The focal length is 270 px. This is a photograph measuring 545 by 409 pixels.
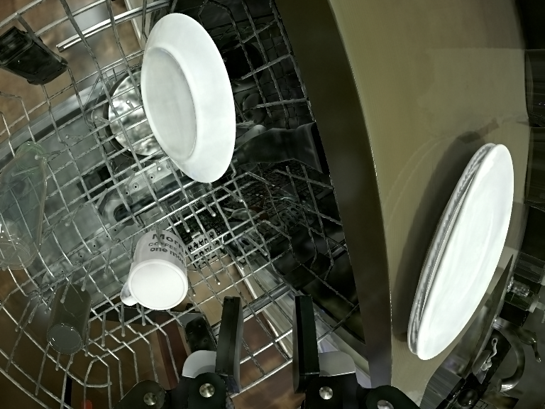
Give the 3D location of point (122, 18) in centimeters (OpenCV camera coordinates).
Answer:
(-20.1, -24.9, 25.6)

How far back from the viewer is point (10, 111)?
0.576 m

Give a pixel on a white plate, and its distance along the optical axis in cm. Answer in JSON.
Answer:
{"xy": [170, 73], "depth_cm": 23.2}

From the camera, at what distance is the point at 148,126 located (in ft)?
1.619

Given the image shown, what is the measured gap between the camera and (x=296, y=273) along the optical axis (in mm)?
492

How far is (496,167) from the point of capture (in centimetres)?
17.2

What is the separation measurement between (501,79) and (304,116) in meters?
0.806

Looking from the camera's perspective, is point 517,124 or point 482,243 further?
point 517,124

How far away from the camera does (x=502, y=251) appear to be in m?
0.352

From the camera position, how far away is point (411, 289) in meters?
0.178

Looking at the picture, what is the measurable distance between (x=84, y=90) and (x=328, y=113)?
0.757 metres

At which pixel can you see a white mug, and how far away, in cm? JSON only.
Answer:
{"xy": [156, 290], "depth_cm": 31.7}

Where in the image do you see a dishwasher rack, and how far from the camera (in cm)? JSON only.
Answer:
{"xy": [22, 60], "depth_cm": 16.2}

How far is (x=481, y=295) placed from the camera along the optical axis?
0.231 meters

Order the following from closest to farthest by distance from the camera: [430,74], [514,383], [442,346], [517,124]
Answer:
[430,74] < [442,346] < [517,124] < [514,383]

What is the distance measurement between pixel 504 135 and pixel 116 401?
181.2 centimetres

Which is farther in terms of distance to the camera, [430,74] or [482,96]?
[482,96]

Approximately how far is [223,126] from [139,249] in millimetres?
225

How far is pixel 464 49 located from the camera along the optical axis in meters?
0.151

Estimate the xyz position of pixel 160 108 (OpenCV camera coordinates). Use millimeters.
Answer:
(-132, -112, 281)
